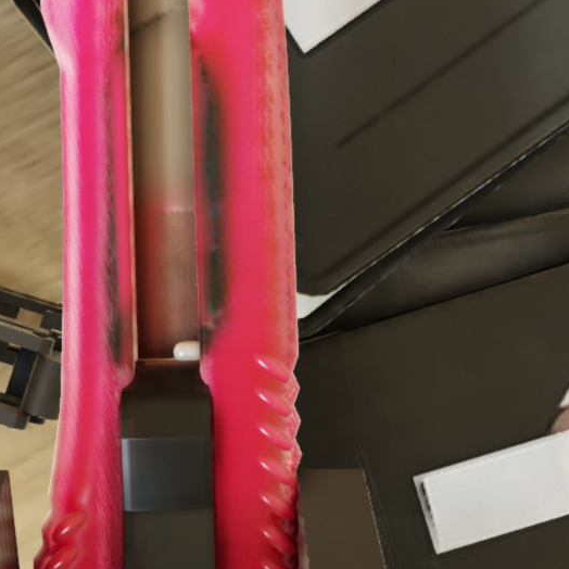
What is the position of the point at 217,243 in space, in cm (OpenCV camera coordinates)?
(-0.8, -0.5, 11.0)

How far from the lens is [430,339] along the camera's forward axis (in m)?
0.260

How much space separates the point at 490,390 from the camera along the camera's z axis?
0.261 metres

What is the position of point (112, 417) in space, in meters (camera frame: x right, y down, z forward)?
(-0.019, 0.015, 0.109)

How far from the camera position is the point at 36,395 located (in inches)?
7.27

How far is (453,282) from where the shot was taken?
267mm

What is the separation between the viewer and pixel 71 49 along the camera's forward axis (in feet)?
0.362

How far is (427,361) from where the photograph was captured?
260 millimetres

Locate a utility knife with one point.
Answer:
(160, 536)

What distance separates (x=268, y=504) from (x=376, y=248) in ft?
0.285

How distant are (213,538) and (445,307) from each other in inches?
6.40

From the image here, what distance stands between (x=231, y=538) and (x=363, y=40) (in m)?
0.109

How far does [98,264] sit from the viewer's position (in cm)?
10.9

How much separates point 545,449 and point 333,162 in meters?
0.114

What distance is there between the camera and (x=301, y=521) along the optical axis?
108mm
